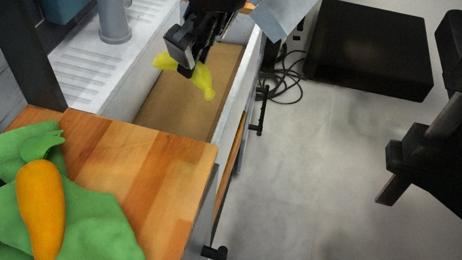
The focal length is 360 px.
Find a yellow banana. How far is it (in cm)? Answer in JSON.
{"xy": [202, 80], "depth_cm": 48.1}
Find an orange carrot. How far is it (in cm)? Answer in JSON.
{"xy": [48, 190], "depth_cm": 31.8}
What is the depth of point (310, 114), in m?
1.299
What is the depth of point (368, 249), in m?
0.975
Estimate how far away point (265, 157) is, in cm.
114.9
